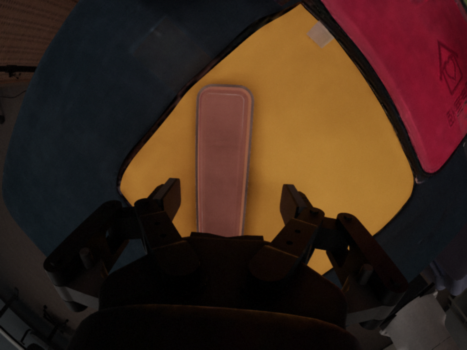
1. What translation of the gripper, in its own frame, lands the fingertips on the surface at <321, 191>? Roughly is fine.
10 cm right, 3 cm down and 6 cm forward
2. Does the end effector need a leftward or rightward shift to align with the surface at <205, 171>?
left
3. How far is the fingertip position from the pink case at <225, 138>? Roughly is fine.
approx. 5 cm
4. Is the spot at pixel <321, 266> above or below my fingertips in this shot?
below
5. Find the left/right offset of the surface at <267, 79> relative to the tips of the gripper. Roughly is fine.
3 cm right
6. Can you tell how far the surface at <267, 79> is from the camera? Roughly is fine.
approx. 18 cm
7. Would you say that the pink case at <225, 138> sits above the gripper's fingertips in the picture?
yes
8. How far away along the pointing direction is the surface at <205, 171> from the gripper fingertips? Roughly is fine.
approx. 3 cm
